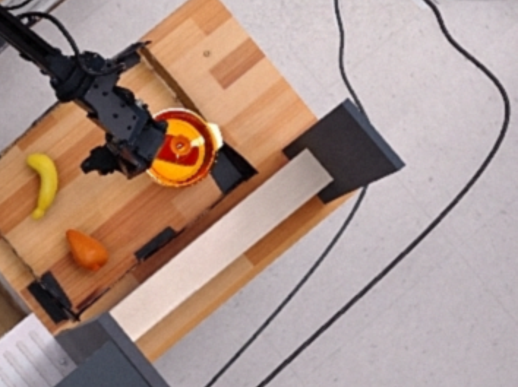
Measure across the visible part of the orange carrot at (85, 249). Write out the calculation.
Physical span ≈ 5.7 cm
Edge pixels: (66, 230), (102, 267)
Span in the image = √((102 − 66)² + (267 − 230)²) = 52 px
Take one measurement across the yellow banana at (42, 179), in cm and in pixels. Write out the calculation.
Physical span ≈ 6.0 cm
Edge pixels: (40, 155), (45, 208)
Span in the image = √((45 − 40)² + (208 − 155)²) = 53 px
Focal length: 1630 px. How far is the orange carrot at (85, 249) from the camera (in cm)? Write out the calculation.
Depth = focal length × physical span / span in the image = 1630 × 5.7 / 52 = 178.7 cm
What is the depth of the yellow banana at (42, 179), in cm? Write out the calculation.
Depth = focal length × physical span / span in the image = 1630 × 6.0 / 53 = 184.5 cm
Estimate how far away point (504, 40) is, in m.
2.455
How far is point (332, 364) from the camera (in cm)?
238.4
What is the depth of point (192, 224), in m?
1.839
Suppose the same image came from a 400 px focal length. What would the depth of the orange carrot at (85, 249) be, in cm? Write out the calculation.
Depth = focal length × physical span / span in the image = 400 × 5.7 / 52 = 43.8 cm
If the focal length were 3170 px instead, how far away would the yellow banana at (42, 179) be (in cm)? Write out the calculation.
Depth = focal length × physical span / span in the image = 3170 × 6.0 / 53 = 358.9 cm
